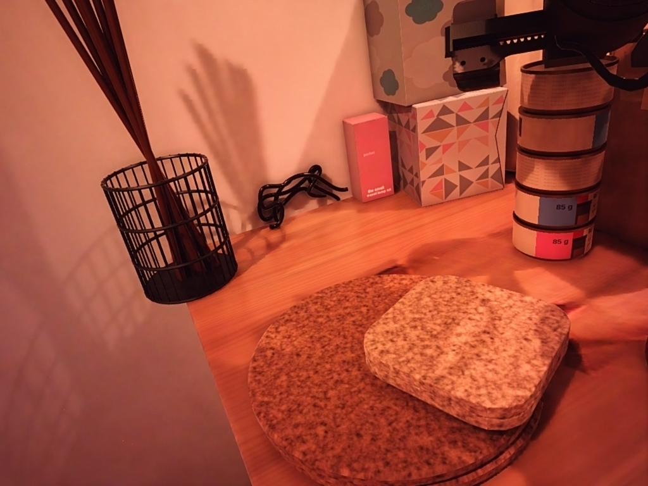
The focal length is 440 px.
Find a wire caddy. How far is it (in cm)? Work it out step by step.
Position in the image: (169, 293)
Endpoints: (124, 243), (223, 215)
Apparent size = √((223 - 124)² + (243 - 215)²) = 103 px
True size ≈ 10.0 cm
Distance = focal length × true size / apparent size = 440 × 10.0 / 103 = 42.7 cm
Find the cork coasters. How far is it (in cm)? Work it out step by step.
Position in the image: (486, 347)
Endpoints: (393, 305), (548, 382)
Apparent size = √((548 - 393)² + (382 - 305)²) = 173 px
True size ≈ 10.0 cm
Distance = focal length × true size / apparent size = 440 × 10.0 / 173 = 25.4 cm
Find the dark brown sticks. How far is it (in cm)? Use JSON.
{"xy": [114, 87], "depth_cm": 37.4}
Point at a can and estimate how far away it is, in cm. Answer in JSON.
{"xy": [551, 213], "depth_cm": 37.2}
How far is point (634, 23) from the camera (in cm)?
21.6
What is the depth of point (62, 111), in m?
0.43
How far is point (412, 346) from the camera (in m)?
0.26
